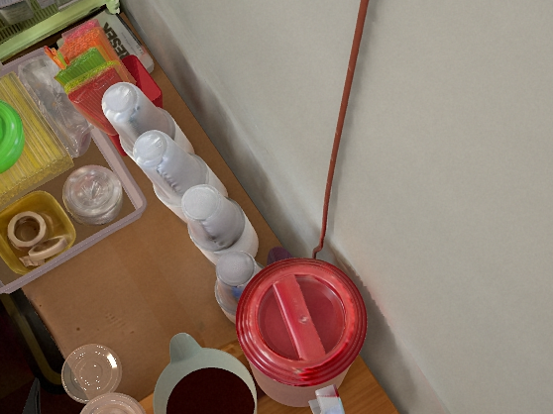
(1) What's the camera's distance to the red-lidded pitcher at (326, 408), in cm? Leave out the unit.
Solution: 122
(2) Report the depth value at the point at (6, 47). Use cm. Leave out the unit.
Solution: 165
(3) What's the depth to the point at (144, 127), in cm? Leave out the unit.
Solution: 143
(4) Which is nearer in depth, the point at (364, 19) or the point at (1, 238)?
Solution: point at (364, 19)
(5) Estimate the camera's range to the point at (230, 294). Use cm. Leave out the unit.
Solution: 143
